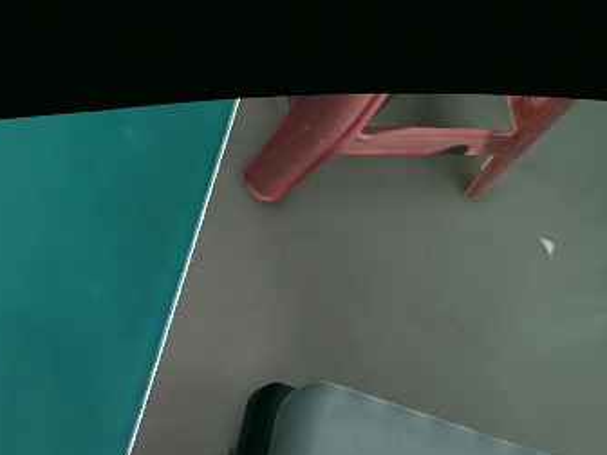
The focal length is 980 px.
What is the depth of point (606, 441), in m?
1.36
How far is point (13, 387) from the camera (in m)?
0.29
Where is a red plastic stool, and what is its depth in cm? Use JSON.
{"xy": [297, 145], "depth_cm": 108.3}
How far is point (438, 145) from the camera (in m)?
1.15
